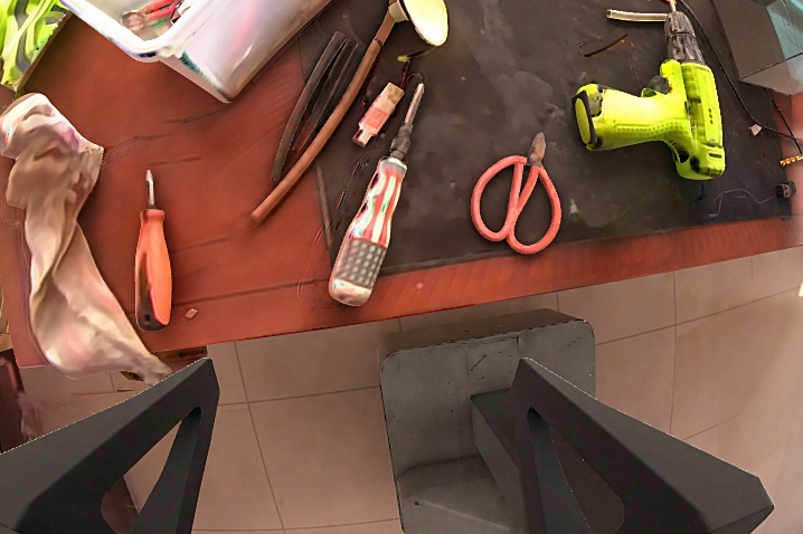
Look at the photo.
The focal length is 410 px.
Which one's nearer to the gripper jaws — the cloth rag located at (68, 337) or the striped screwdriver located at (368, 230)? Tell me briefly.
It's the striped screwdriver.
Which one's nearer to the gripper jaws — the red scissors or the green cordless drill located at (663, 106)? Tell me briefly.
It's the red scissors.
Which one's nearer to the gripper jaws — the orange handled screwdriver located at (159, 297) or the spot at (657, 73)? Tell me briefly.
It's the orange handled screwdriver located at (159, 297).
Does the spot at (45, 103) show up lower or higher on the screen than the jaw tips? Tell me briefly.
In the shot, the spot at (45, 103) appears higher than the jaw tips.
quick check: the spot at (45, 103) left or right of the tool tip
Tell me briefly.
For the spot at (45, 103), it's left.
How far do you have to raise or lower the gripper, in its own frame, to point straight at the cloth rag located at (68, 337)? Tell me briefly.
You'd move 12.6 centimetres down.
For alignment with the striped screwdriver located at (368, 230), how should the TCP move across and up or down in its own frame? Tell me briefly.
Move the gripper 0.2 centimetres left and 3.5 centimetres down.
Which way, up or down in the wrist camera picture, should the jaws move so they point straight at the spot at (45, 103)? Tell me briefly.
Up, in the camera frame.
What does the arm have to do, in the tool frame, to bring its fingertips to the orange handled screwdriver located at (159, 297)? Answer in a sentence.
The gripper should go 17.5 centimetres left, 8.1 centimetres down and 17.5 centimetres forward.
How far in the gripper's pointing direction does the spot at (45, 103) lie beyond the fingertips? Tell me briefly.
The spot at (45, 103): 20.4 centimetres.
